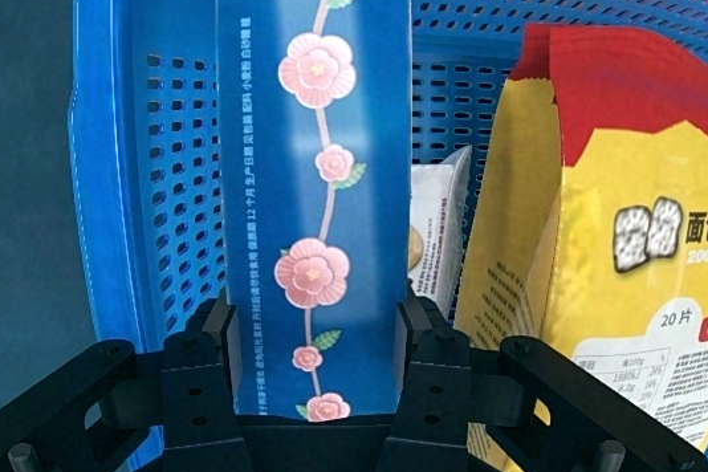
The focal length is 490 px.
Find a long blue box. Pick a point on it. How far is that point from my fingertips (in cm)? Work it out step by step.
Where the fingertips would meet: pixel (317, 317), depth ≈ 15.1 cm
Long blue box: pixel (332, 186), depth ≈ 12.5 cm
Forward = object depth − fingertip depth = 12.5 − 15.1 = -2.6 cm
Right of the fingertips ≈ 0.3 cm
Down from the fingertips ≈ -3.8 cm
Straight-line distance = √(forward² + right² + down²) = √((-2.6)² + 0.3² + (-3.8)²) = 4.6 cm
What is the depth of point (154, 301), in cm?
14.9
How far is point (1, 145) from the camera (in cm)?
23.4
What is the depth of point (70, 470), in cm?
8.3
